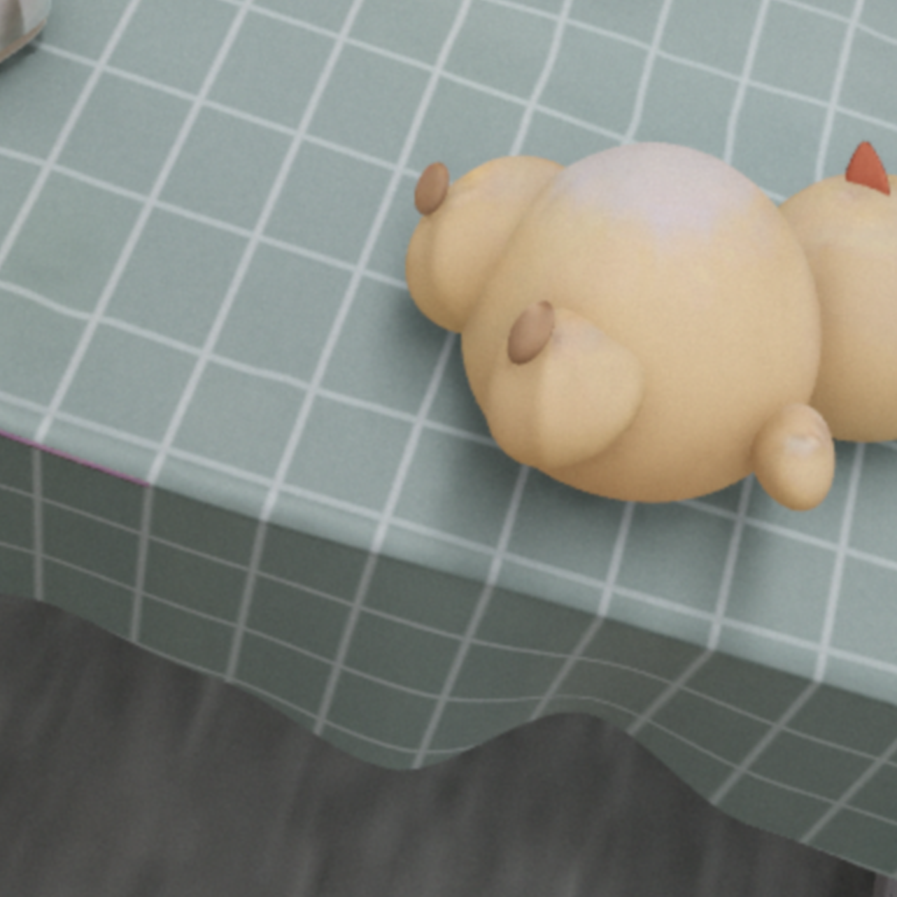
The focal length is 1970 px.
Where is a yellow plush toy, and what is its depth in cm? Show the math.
Location: (553, 276)
Edges: (704, 153), (704, 493)
Size in the image = 493 - 153 = 340 px
Real size: about 10.5 cm
Depth = focal length * real size / size in the image = 1970 * 10.5 / 340 = 60.8 cm
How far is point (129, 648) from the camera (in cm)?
134.4
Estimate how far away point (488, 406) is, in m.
0.587
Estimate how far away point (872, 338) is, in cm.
62.6
